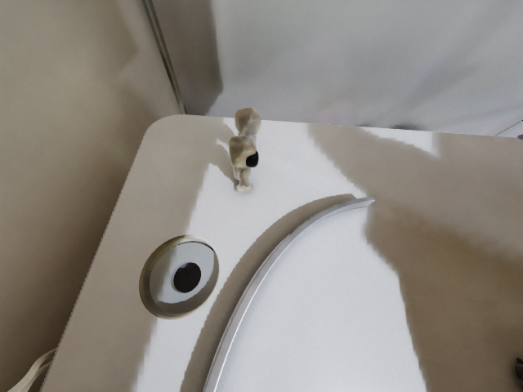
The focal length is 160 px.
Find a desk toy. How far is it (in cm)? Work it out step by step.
Position in the image: (248, 153)
Endpoints: (232, 165), (258, 160)
Apparent span = √((258 − 232)² + (165 − 160)²) = 26 px
Real span ≈ 2.5 cm
Distance = focal length × real span ÷ apparent span = 160 × 2.5 ÷ 26 = 15.4 cm
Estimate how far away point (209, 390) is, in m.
0.099
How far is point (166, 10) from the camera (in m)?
0.276
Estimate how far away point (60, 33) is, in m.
0.139
